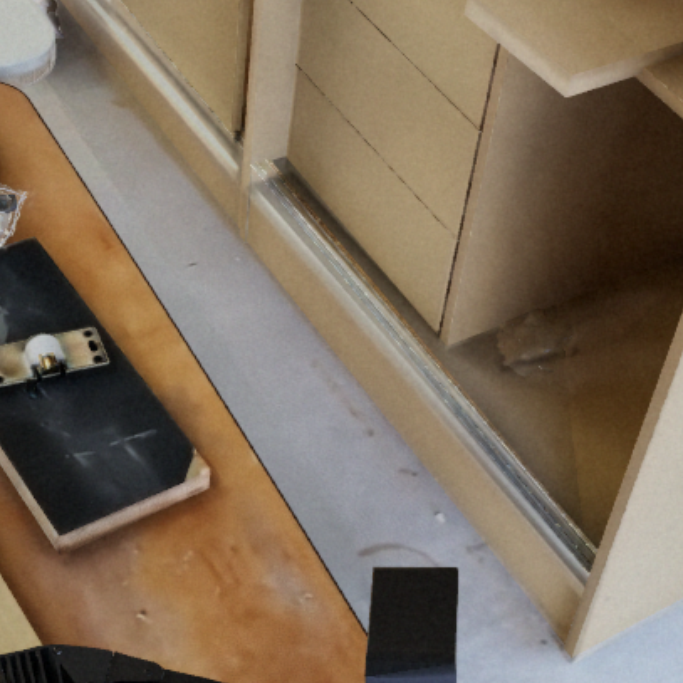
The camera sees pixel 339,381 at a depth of 2.10 metres.
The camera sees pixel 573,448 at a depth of 1.85 metres.
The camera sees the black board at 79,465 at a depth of 0.93 metres.
